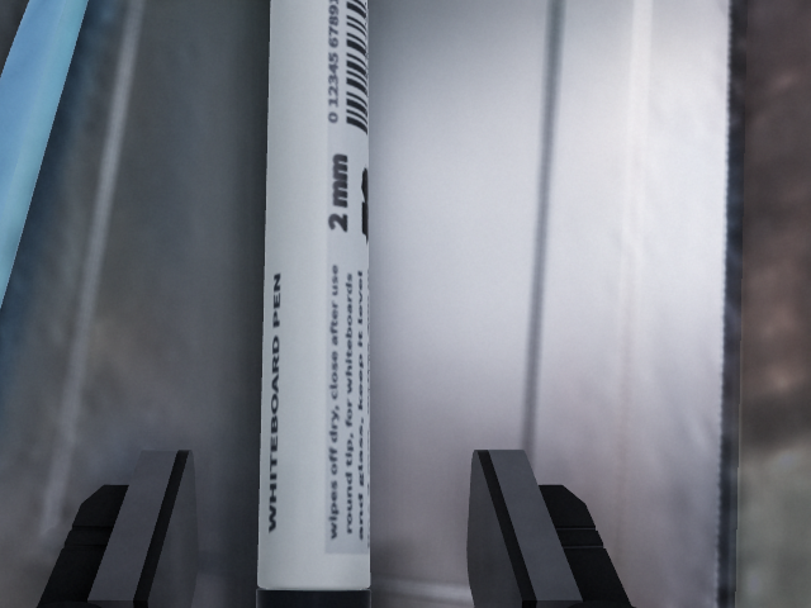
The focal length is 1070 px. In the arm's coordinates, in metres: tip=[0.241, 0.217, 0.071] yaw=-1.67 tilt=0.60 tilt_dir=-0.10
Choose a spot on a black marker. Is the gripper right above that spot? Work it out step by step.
Black marker: pixel (333, 156)
Spot straight below the gripper: (332, 527)
Gap right in the image ≈ -0.001 m
Gap up in the image ≈ 0.058 m
Image right, in the arm's axes = (cos(yaw), sin(yaw)) = (cos(-1.67), sin(-1.67)) = (-0.099, -0.995)
Image up, in the arm's axes = (-sin(yaw), cos(yaw)) = (0.995, -0.099)
Move = gap right · image right + gap up · image up = -0.001 · (-0.099, -0.995) + 0.058 · (0.995, -0.099) = (0.058, -0.005) m
Target = tip + move = (0.241, 0.217) + (0.058, -0.005) = (0.299, 0.212) m
Length of the move = √(0.058² + (-0.005)²) = 0.058 m
Lined up (within 0.02 m)? 0.058 ≥ 0.02, so no
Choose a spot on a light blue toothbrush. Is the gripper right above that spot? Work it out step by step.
Light blue toothbrush: pixel (42, 55)
Spot straight below the gripper: (332, 527)
Gap right in the image ≈ -0.050 m
Gap up in the image ≈ 0.079 m
Image right, in the arm's axes = (cos(yaw), sin(yaw)) = (cos(-1.67), sin(-1.67)) = (-0.099, -0.995)
Image up, in the arm's axes = (-sin(yaw), cos(yaw)) = (0.995, -0.099)
Move = gap right · image right + gap up · image up = -0.050 · (-0.099, -0.995) + 0.079 · (0.995, -0.099) = (0.084, 0.042) m
Target = tip + move = (0.241, 0.217) + (0.084, 0.042) = (0.325, 0.259) m
Length of the move = √(0.084² + 0.042²) = 0.094 m
Lined up (within 0.02 m)? 0.094 ≥ 0.02, so no
